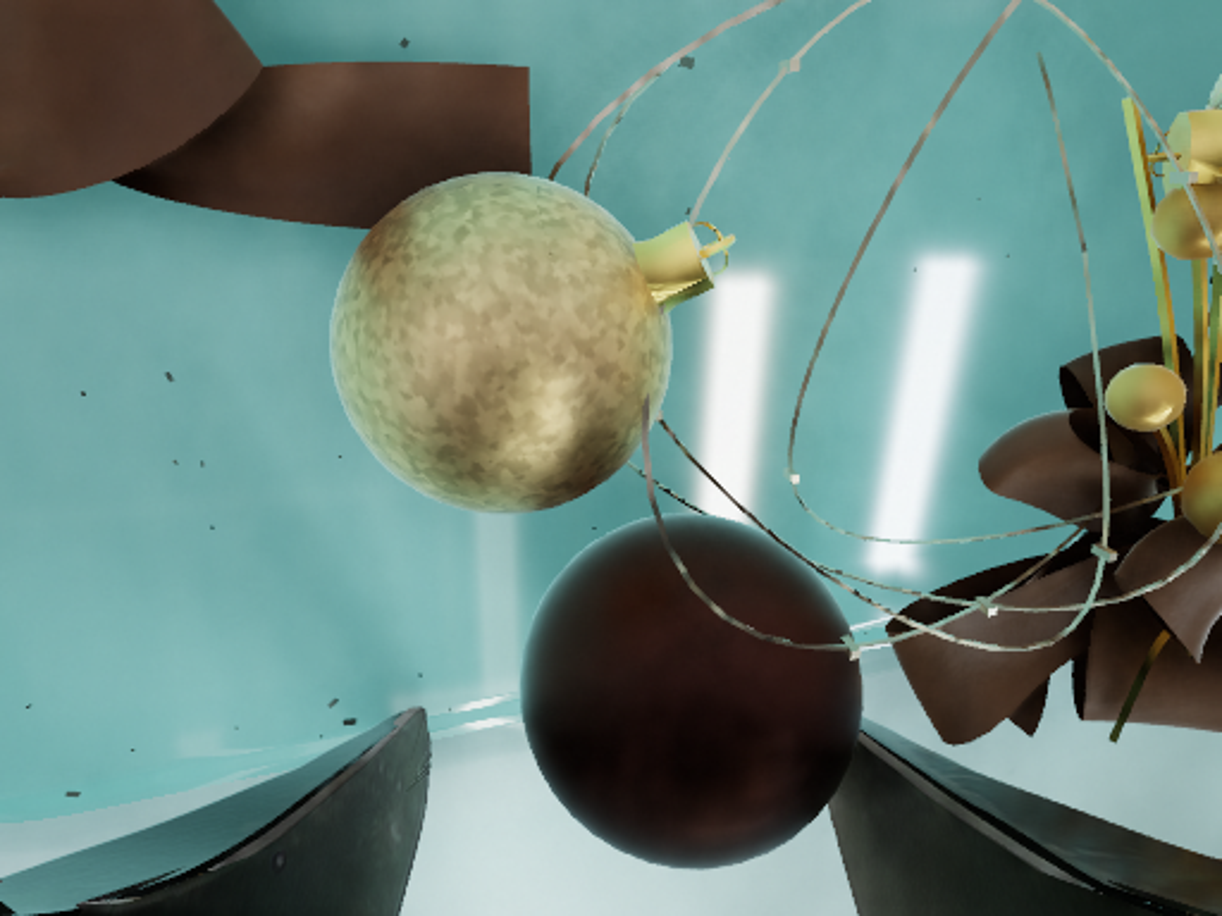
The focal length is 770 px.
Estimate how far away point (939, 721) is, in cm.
13.5
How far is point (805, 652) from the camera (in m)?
0.09
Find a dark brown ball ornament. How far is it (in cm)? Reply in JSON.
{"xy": [729, 750], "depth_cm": 8.8}
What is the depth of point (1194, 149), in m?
0.10
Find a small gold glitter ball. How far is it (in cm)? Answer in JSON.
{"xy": [435, 356], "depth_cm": 7.1}
